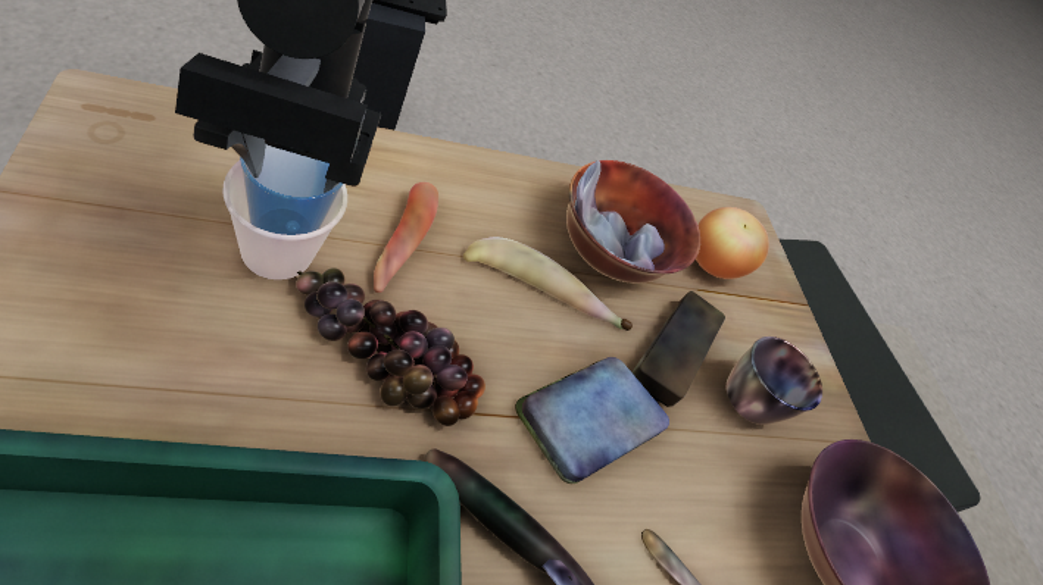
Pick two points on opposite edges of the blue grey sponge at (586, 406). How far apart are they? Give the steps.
True size ≈ 7.7 cm
Edge pixels: (568, 375), (618, 458)
Size in pixels = sqrt((618 - 568)^2 + (458 - 375)^2) = 97 px
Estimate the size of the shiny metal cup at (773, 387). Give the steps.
True size ≈ 8.3 cm
Edge pixels: (745, 418), (804, 353)
Size in pixels = sqrt((804 - 745)^2 + (418 - 353)^2) = 88 px
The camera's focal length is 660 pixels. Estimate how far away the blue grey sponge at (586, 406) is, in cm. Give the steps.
Depth = focal length * true size / size in pixels = 660 * 7.7 / 97 = 52.4 cm
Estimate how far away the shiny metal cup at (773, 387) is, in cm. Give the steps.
Depth = focal length * true size / size in pixels = 660 * 8.3 / 88 = 62.3 cm
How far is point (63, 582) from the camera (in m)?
0.378
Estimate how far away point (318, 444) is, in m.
0.479
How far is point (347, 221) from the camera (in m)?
0.618
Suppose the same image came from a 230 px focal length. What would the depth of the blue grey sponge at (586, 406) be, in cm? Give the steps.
Depth = focal length * true size / size in pixels = 230 * 7.7 / 97 = 18.3 cm
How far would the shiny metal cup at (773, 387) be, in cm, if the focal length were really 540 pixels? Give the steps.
Depth = focal length * true size / size in pixels = 540 * 8.3 / 88 = 50.9 cm
